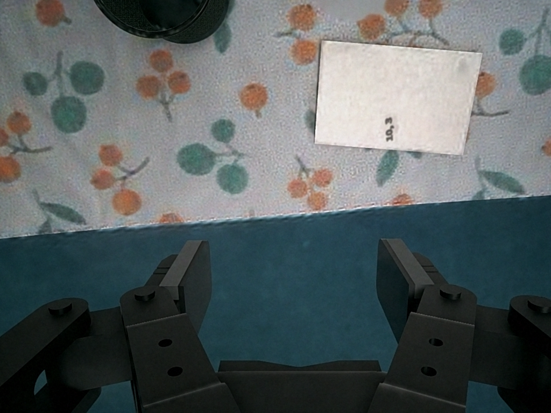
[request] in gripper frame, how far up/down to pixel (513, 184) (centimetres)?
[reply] down: 3.8 centimetres
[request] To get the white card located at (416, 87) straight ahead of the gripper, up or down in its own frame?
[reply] up
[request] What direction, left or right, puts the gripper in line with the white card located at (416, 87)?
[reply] right
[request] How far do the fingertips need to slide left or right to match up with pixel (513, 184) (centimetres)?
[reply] right: 21.7 centimetres
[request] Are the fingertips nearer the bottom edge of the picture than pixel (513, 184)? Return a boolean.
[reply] true
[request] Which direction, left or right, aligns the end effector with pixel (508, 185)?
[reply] right
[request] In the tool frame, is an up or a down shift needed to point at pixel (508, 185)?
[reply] down
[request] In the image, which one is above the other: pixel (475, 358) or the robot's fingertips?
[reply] the robot's fingertips
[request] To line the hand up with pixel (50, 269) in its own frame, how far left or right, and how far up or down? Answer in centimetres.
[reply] left: 25.0 centimetres / down: 13.4 centimetres
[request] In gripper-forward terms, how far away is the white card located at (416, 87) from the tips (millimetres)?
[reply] 277 millimetres
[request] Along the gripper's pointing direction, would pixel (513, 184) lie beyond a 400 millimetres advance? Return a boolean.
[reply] false
